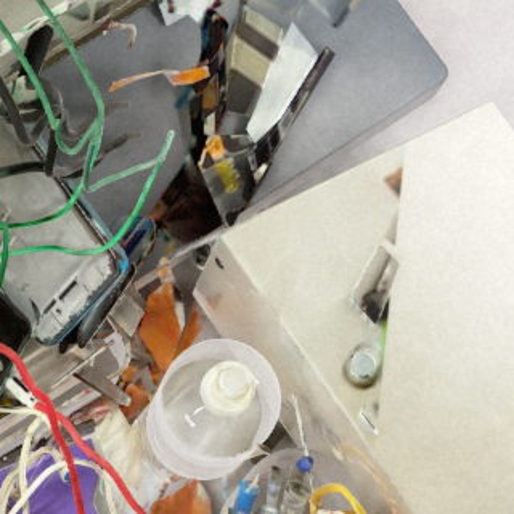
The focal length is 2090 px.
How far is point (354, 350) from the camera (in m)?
1.13
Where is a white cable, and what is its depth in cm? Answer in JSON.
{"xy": [20, 469], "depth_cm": 120.7}
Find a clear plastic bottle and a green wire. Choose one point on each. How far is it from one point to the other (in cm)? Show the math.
Clear plastic bottle: pixel (174, 434), depth ≈ 115.5 cm
Green wire: pixel (60, 31), depth ≈ 97.4 cm
Offset across the image ≈ 21.9 cm
Depth offset = 115.5 - 97.4 = 18.1 cm
Total distance = √(offset across the image² + depth offset²) = √(21.9² + 18.1²) = 28.4 cm
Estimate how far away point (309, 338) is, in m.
1.13
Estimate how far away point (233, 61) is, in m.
1.29
